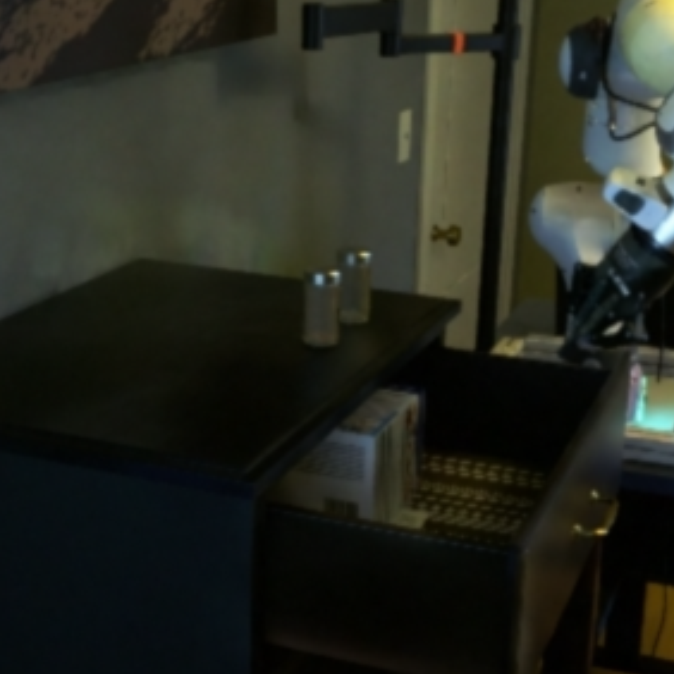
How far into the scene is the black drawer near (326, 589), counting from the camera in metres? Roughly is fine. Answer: 1.3m, roughly.
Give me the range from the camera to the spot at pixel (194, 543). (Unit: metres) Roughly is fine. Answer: 1.3m or so.
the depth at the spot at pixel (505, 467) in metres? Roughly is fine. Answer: It's about 1.7m away.
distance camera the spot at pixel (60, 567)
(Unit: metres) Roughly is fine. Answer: I'd estimate 1.3m.
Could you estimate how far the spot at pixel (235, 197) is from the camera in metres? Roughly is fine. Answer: Approximately 2.2m.
